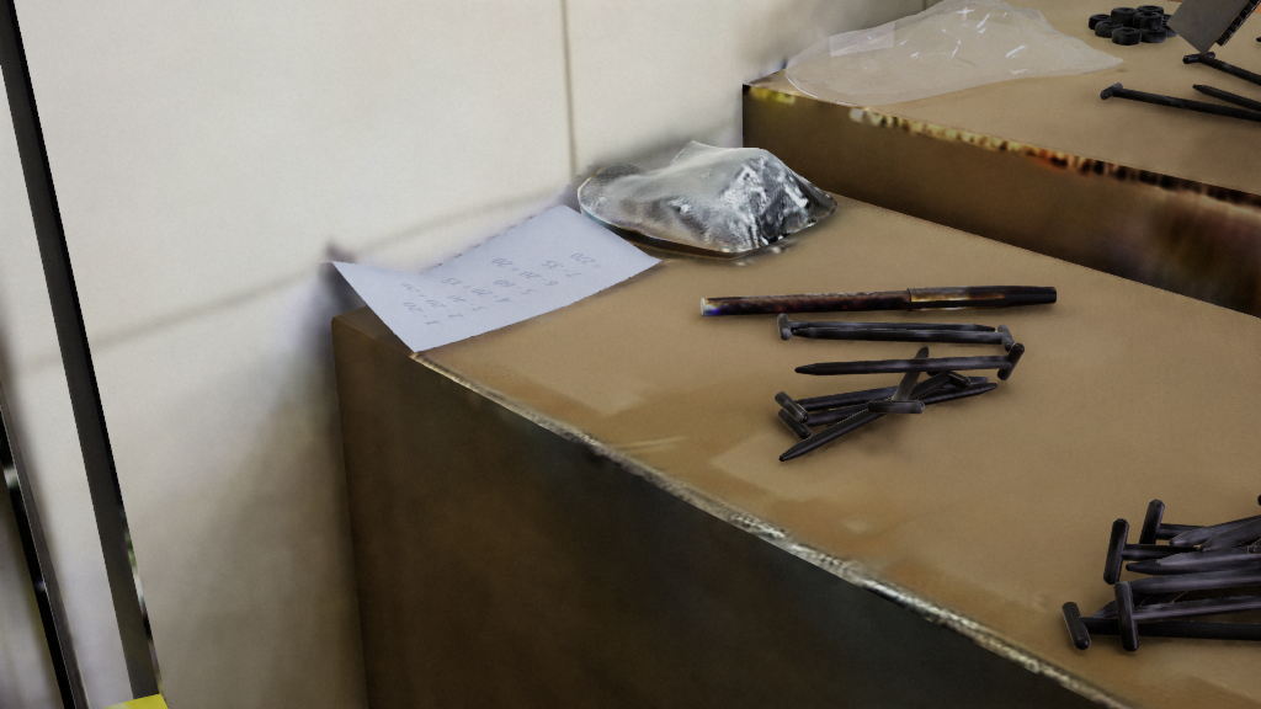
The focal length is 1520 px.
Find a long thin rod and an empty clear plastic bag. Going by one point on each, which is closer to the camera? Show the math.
Long thin rod: pixel (897, 299), depth ≈ 64.3 cm
Empty clear plastic bag: pixel (1015, 35), depth ≈ 81.1 cm
Comparison: 64.3 < 81.1
Closer: long thin rod
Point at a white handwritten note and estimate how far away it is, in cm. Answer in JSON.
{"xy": [505, 293], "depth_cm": 65.9}
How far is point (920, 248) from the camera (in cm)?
71.6
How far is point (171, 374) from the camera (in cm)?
60.0
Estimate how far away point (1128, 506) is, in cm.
50.3
